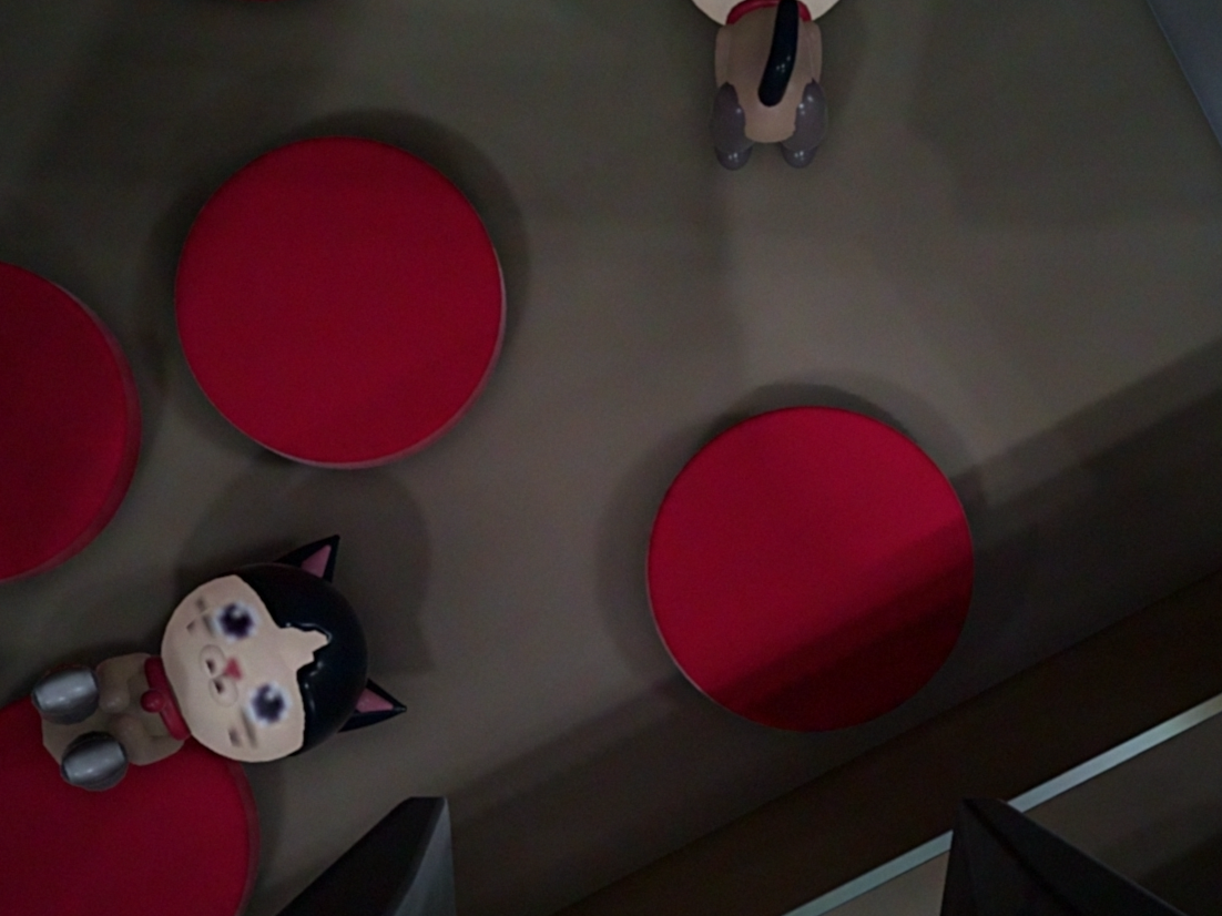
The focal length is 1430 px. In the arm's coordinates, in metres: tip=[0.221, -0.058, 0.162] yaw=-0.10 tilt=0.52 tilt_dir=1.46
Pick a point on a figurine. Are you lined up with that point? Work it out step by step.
Figurine: at (213, 679)
Where the gripper would land: (649, 743)
Error right in the picture: about -0.056 m
Error up in the picture: about 0.010 m
Picture right, in the arm's axes = (cos(yaw), sin(yaw)) = (cos(-0.10), sin(-0.10)) = (0.995, -0.100)
Picture up, in the arm's axes = (-sin(yaw), cos(yaw)) = (0.100, 0.995)
Move = error right * picture right + error up * picture up = -0.056 * (0.995, -0.100) + 0.010 * (0.100, 0.995) = (-0.055, 0.016) m
Target = tip + move = (0.221, -0.058) + (-0.055, 0.016) = (0.166, -0.042) m
Length of the move = sqrt((-0.055)^2 + 0.016^2) = 0.057 m
Lined up (within 0.02 m)? 0.057 >= 0.02, so no
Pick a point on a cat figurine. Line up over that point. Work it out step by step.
Cat figurine: at (762, 89)
Where the gripper would land: (649, 743)
Error right in the picture: about 0.014 m
Error up in the picture: about 0.085 m
Picture right, in the arm's axes = (cos(yaw), sin(yaw)) = (cos(-0.10), sin(-0.10)) = (0.995, -0.100)
Picture up, in the arm's axes = (-sin(yaw), cos(yaw)) = (0.100, 0.995)
Move = error right * picture right + error up * picture up = 0.014 * (0.995, -0.100) + 0.085 * (0.100, 0.995) = (0.022, 0.083) m
Target = tip + move = (0.221, -0.058) + (0.022, 0.083) = (0.243, 0.025) m
Length of the move = sqrt(0.022^2 + 0.083^2) = 0.086 m
Lined up to begin with (within 0.02 m)? 0.086 >= 0.02, so no
